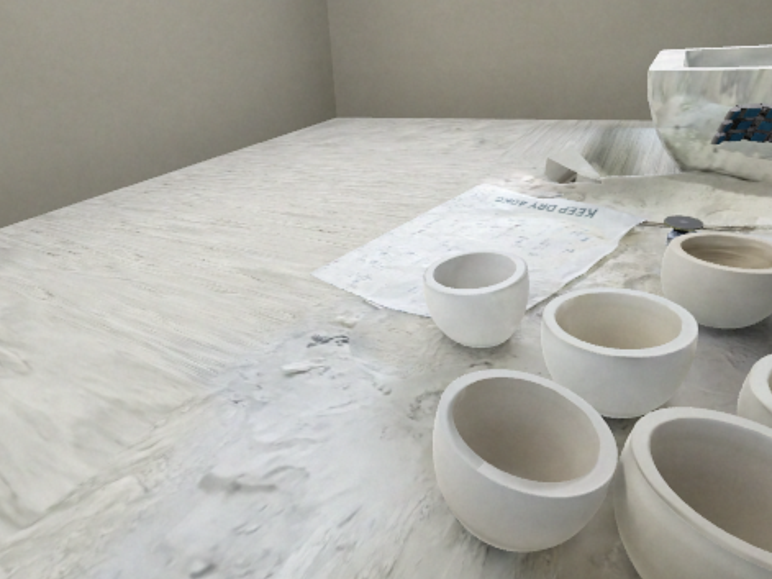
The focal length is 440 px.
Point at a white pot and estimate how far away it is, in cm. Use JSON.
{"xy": [544, 484], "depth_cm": 50.4}
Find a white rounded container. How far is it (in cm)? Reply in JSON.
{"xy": [746, 266], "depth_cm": 101.1}
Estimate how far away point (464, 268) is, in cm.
106.8
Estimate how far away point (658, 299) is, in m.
0.782
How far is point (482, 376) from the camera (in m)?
0.667
